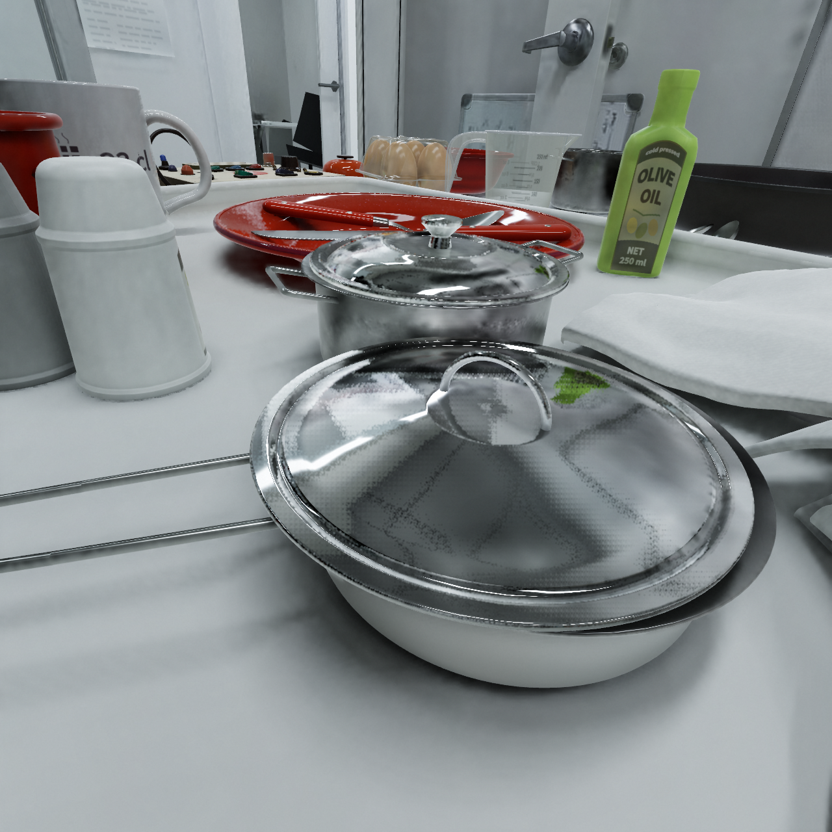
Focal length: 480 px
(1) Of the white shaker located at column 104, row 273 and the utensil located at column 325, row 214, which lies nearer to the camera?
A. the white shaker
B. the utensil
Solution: A. the white shaker
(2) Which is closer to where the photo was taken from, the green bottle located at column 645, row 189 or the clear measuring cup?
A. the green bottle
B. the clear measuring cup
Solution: A. the green bottle
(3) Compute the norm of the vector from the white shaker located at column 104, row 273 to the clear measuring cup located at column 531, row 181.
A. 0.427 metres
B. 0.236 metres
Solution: A. 0.427 metres
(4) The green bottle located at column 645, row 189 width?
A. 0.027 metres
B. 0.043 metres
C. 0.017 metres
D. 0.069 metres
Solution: B. 0.043 metres
